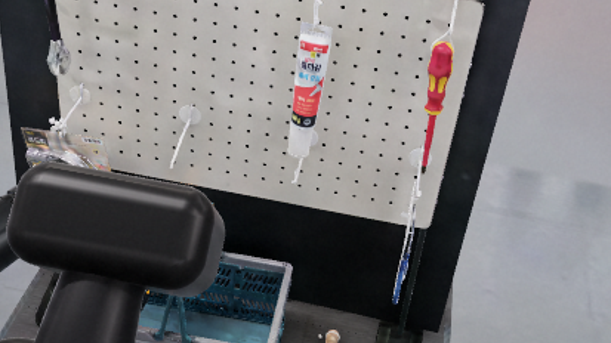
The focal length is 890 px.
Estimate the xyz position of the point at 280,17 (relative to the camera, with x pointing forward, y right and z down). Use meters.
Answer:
(1.217, -0.035, -0.212)

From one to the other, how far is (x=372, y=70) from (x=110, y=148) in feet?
1.483

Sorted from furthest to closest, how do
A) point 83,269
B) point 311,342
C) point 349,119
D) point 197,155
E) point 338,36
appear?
point 311,342
point 197,155
point 349,119
point 338,36
point 83,269

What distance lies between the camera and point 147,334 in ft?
4.382

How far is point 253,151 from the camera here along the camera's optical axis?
136.6cm

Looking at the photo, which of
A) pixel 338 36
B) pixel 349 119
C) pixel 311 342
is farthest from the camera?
pixel 311 342

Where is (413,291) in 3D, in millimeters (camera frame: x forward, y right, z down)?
(1529, 186, 208)

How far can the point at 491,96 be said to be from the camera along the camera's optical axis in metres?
1.279

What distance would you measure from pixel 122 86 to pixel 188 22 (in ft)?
0.536

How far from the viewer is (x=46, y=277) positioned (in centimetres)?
160.5

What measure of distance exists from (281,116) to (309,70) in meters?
0.170

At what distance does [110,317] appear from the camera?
2.083 feet

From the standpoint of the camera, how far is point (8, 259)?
110.7cm

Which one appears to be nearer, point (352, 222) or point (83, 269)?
point (83, 269)

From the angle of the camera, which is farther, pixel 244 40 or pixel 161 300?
pixel 161 300

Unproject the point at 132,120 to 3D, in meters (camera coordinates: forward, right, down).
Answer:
(1.371, -0.268, -0.079)

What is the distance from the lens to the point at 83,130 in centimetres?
140.2

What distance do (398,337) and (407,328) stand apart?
0.093 feet

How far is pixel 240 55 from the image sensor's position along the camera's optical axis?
126.5 cm

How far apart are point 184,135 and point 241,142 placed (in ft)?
0.299

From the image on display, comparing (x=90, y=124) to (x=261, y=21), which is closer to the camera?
(x=261, y=21)

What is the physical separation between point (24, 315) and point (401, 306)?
65.4 centimetres

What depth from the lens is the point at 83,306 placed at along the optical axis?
2.072ft
